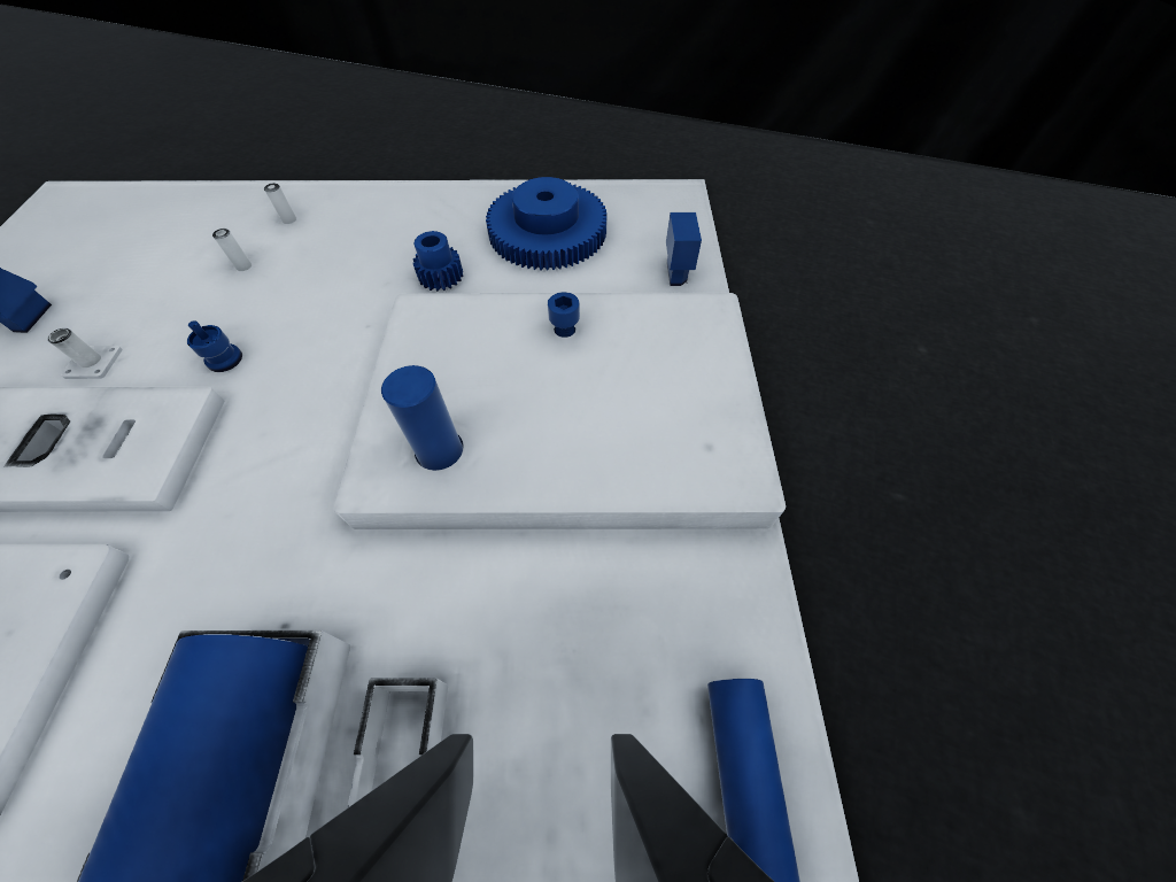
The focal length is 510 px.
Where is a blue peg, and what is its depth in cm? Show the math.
Pixel: (426, 405)
Edge pixels: (400, 429), (446, 406)
Apparent span = sqrt((446 - 400)**2 + (429 - 406)**2) = 51 px
Actual span ~ 1.5 cm
Depth = focal length * actual span / apparent span = 510 * 1.5 / 51 = 15.0 cm
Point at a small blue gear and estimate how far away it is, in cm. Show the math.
Pixel: (443, 271)
Edge pixels: (413, 266), (459, 255)
Apparent span = sqrt((459 - 413)**2 + (266 - 255)**2) = 47 px
Actual span ~ 2.2 cm
Depth = focal length * actual span / apparent span = 510 * 2.2 / 47 = 23.9 cm
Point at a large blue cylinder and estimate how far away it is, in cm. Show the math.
Pixel: (210, 699)
Edge pixels: (136, 740), (272, 796)
Apparent span = sqrt((272 - 136)**2 + (796 - 740)**2) = 147 px
Actual span ~ 3.3 cm
Depth = focal length * actual span / apparent span = 510 * 3.3 / 147 = 11.4 cm
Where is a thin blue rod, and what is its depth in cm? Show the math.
Pixel: (736, 722)
Edge pixels: (721, 787), (780, 776)
Apparent span = sqrt((780 - 721)**2 + (787 - 776)**2) = 60 px
Actual span ~ 1.5 cm
Depth = focal length * actual span / apparent span = 510 * 1.5 / 60 = 12.8 cm
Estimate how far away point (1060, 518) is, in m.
0.19
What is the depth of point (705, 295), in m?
0.22
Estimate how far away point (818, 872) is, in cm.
12.8
